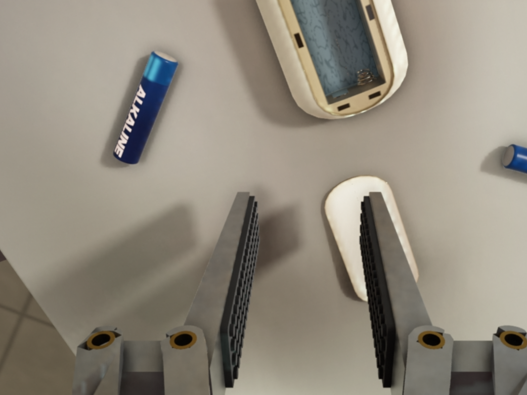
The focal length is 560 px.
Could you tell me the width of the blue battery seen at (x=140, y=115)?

roughly 0.010 m

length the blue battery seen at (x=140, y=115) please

roughly 0.044 m

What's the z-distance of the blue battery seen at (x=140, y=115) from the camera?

roughly 0.205 m

